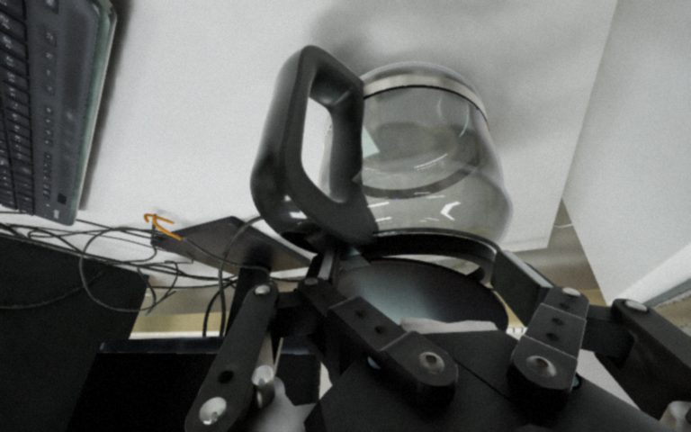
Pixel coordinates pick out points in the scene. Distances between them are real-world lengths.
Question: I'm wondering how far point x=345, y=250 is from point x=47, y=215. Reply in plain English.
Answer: 0.536 metres or so.

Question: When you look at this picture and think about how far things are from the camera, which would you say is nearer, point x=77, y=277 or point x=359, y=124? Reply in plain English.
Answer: It's point x=359, y=124.

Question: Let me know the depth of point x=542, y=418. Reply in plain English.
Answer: 0.062 metres, roughly.

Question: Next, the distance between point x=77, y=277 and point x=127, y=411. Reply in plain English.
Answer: It comes to 0.410 metres.

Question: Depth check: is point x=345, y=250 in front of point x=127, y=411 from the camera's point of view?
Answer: yes

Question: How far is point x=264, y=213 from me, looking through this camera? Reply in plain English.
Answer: Depth: 0.137 metres.

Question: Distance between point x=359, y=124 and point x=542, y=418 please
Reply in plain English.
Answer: It comes to 0.171 metres.

